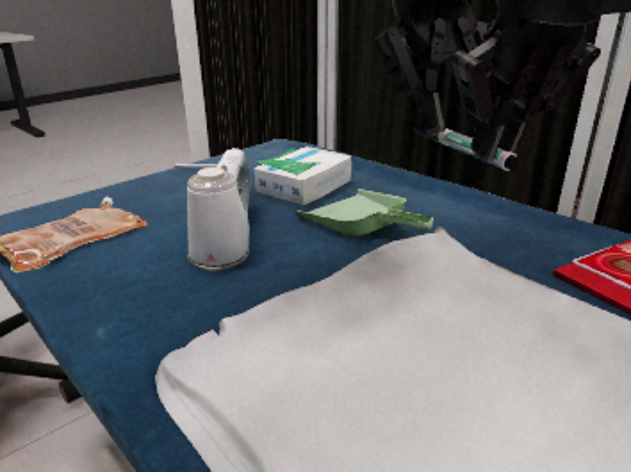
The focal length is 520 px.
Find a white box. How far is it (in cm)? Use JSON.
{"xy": [309, 191], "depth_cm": 76.4}
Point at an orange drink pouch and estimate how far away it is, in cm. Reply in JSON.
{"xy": [66, 234], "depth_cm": 68.5}
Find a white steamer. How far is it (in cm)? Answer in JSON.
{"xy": [227, 239], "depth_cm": 59.6}
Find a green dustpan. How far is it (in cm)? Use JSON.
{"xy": [368, 209], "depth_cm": 73.7}
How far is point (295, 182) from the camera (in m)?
0.757
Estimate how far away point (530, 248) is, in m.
0.619
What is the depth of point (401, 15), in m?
0.502
